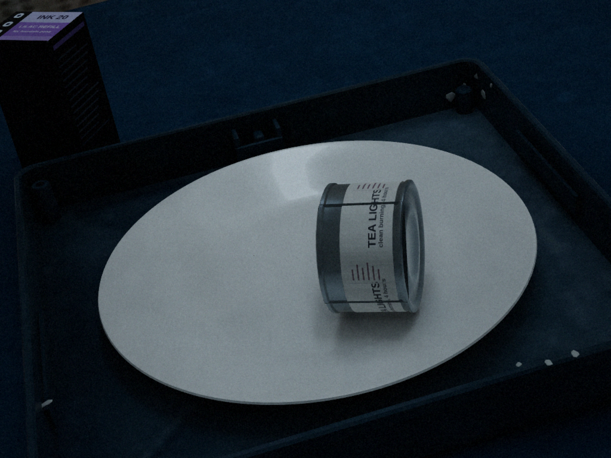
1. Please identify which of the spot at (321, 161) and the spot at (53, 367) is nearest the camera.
the spot at (53, 367)
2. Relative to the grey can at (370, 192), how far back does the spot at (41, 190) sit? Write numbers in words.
one hundred forty-two millimetres
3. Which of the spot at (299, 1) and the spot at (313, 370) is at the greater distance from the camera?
the spot at (299, 1)
